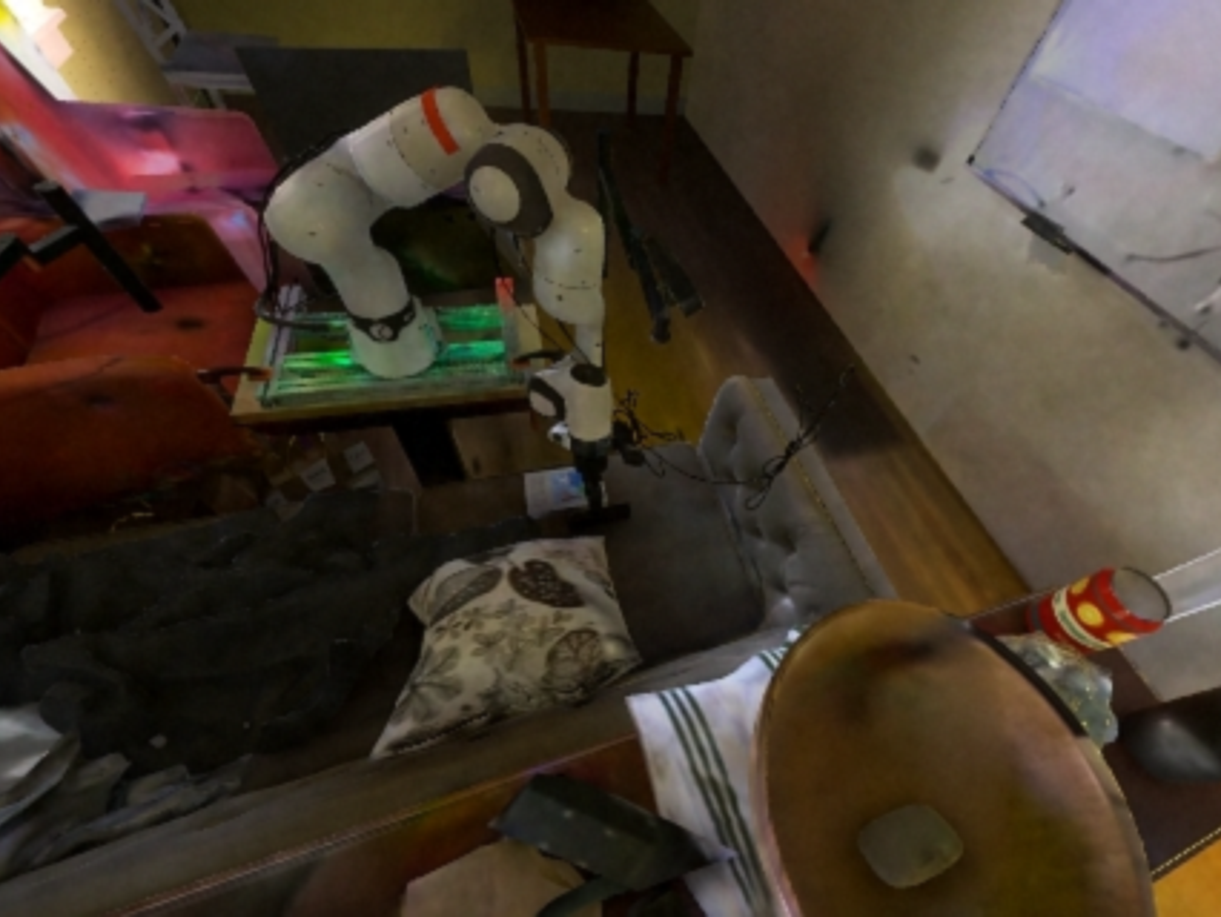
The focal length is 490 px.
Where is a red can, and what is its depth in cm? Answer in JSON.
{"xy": [1087, 617], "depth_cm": 50.1}
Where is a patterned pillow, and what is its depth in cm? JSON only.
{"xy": [540, 646], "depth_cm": 83.2}
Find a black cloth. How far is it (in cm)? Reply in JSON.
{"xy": [253, 643], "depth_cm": 93.9}
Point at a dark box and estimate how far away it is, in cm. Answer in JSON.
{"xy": [626, 843], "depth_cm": 36.4}
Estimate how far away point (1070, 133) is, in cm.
151.2
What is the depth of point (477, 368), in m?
1.08
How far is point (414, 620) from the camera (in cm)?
106.6
